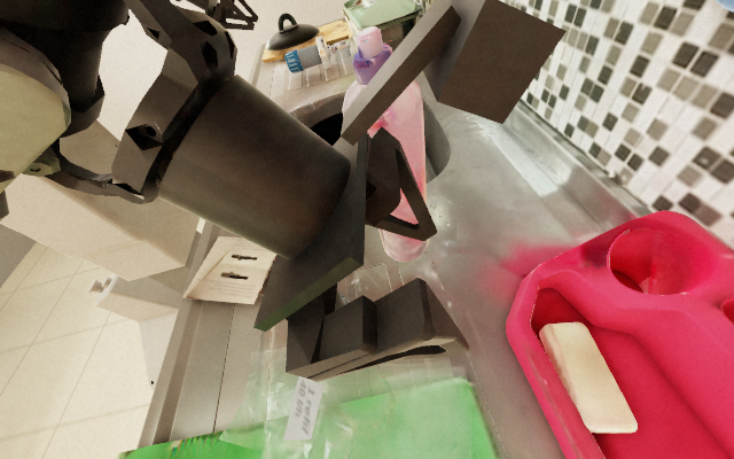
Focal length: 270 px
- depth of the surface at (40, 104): 7.0 centimeters
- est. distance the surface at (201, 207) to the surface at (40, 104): 4.4 centimeters
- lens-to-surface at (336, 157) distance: 11.3 centimeters
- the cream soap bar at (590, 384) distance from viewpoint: 20.0 centimeters
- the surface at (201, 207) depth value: 9.6 centimeters
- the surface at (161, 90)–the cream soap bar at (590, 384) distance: 30.1 centimeters
